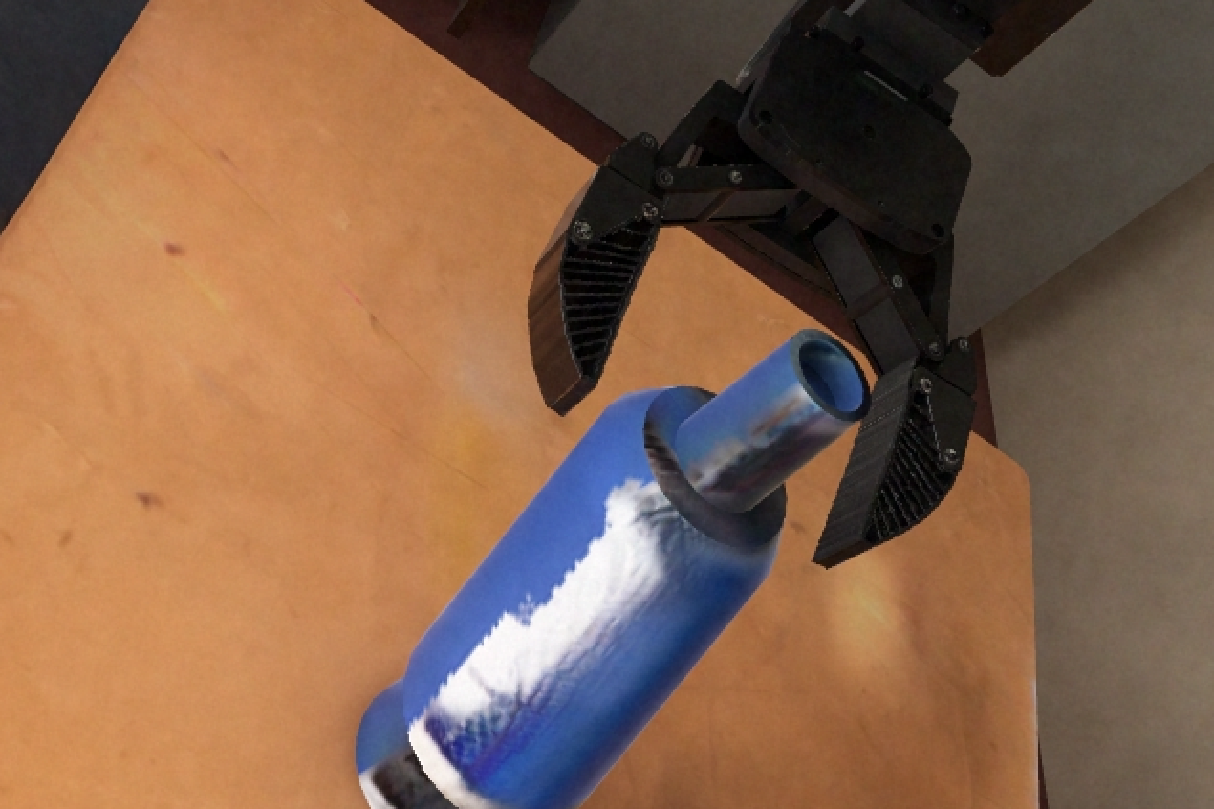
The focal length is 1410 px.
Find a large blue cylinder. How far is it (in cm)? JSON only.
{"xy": [612, 578], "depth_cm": 38.9}
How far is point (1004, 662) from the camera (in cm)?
75.9
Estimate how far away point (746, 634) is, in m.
0.65
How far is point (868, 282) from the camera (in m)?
0.47
